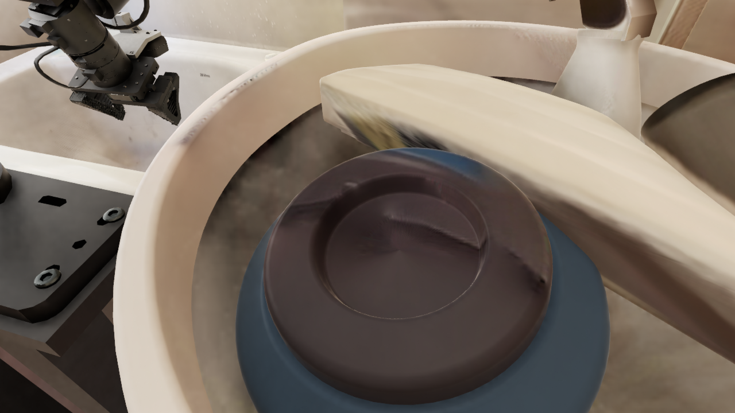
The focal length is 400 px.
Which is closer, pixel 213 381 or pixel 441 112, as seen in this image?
pixel 213 381

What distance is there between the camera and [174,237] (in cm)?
12.9

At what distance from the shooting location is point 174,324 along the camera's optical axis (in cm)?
10.5

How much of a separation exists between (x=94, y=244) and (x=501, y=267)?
0.175 meters

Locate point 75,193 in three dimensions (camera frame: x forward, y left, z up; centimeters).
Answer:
(20.7, 15.0, 0.7)

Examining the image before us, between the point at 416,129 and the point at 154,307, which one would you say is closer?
the point at 154,307

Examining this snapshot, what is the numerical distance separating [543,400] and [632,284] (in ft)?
0.168

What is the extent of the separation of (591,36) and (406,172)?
0.148 meters

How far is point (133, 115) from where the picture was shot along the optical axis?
753mm

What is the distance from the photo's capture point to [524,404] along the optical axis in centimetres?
10.4

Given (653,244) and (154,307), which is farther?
(653,244)

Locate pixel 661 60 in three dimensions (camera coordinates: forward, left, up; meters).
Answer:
(0.229, -0.167, 0.083)

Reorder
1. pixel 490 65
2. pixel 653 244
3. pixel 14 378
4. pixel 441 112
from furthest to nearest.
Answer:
pixel 14 378 > pixel 490 65 > pixel 441 112 > pixel 653 244

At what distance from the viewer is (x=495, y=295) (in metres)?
0.109

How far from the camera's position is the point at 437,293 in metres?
0.121

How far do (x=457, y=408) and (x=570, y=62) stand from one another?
0.207m

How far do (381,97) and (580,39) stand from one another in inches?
4.96

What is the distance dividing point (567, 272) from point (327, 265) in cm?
7.5

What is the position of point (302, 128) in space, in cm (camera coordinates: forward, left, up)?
(23.1, 3.7, 4.5)

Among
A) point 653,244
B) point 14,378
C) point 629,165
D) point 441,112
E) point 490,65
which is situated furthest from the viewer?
point 14,378

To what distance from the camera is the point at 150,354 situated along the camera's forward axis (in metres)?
0.086

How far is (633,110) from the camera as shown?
0.716ft

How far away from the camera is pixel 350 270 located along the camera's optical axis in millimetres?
131
